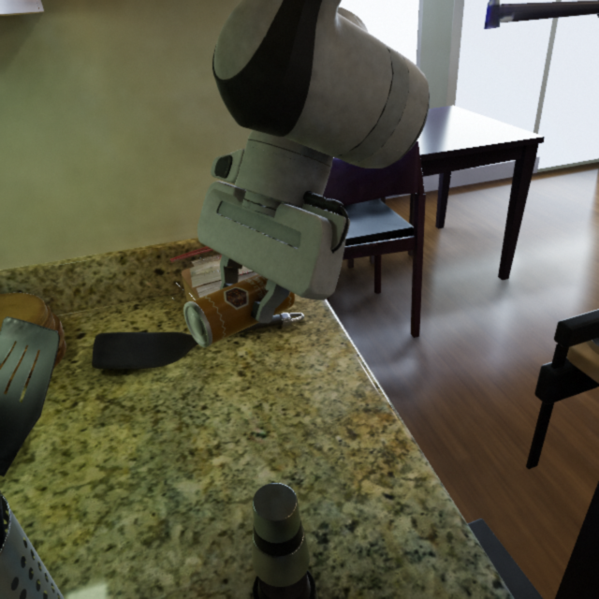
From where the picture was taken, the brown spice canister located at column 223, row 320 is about 488 millimetres away.
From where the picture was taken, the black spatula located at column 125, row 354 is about 770 millimetres away.
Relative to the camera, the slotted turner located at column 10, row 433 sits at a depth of 352 millimetres.
